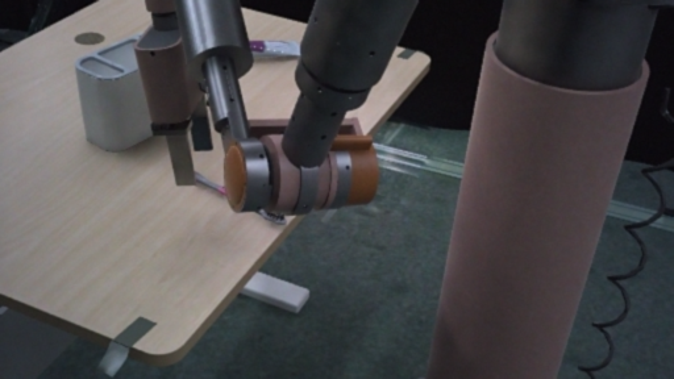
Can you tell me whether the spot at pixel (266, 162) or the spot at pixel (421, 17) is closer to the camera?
The spot at pixel (266, 162) is in front.
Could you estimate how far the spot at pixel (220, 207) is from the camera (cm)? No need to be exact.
The spot at pixel (220, 207) sits about 107 cm away.
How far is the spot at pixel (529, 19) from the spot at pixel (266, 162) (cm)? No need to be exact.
About 34 cm apart.
